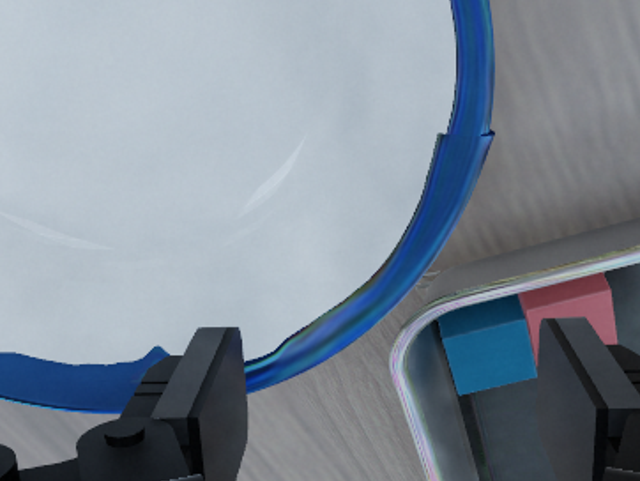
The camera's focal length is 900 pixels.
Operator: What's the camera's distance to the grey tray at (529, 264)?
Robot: 212 millimetres from the camera.
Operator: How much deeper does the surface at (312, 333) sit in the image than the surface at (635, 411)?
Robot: It's 79 millimetres farther away.
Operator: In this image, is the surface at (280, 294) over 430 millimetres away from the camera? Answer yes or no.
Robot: No.
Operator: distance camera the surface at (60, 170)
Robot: 197 millimetres, roughly.
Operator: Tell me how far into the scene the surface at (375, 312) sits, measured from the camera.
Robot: Estimated at 183 millimetres.
